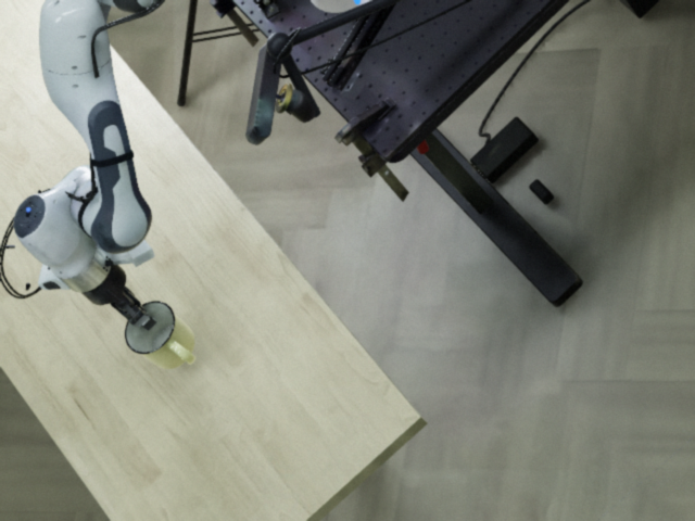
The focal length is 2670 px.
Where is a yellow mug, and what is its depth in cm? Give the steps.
Position in the image: (172, 337)
Endpoints: (144, 356), (181, 320)
Size in the image = sqrt((181 - 144)^2 + (356 - 320)^2) = 52 px
Physical size ≈ 8.6 cm
Distance = focal length * physical size / size in the image = 2670 * 8.6 / 52 = 441.6 cm
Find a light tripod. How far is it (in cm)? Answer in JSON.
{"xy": [182, 90], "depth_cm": 562.8}
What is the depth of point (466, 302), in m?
5.182
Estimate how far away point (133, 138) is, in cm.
479.0
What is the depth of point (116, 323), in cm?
463.6
